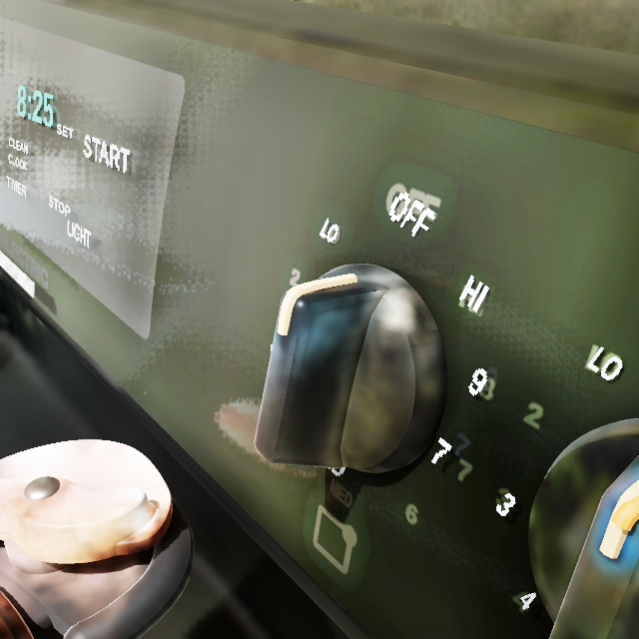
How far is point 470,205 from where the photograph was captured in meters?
0.155

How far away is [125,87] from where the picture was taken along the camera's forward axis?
0.263 meters

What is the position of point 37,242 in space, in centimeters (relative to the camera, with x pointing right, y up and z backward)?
(-12.5, 3.4, -33.3)

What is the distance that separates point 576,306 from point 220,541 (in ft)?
0.910

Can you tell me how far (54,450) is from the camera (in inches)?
9.60

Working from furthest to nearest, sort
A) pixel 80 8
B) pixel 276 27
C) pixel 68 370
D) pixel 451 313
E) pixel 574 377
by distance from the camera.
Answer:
pixel 68 370, pixel 80 8, pixel 276 27, pixel 451 313, pixel 574 377

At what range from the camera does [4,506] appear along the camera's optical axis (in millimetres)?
213

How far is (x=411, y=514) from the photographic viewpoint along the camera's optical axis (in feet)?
0.566

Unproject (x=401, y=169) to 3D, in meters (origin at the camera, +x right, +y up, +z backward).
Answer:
(0.019, 0.034, -0.169)

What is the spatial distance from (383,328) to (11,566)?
0.445 ft

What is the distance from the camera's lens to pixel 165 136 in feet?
0.801

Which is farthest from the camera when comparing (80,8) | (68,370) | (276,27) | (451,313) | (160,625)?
(68,370)

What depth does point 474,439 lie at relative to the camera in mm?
157

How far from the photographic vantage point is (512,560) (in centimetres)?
15.2

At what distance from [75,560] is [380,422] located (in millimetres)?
102

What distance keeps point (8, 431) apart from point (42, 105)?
0.259 m

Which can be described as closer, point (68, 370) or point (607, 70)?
point (607, 70)

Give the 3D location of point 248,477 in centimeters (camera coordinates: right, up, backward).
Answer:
(-2.1, -4.7, -22.4)

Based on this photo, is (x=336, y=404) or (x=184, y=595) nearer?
(x=336, y=404)

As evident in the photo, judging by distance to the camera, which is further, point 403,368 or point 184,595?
point 184,595

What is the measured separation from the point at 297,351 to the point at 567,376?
0.054 metres

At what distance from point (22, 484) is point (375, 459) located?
113 mm

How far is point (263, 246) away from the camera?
0.681ft
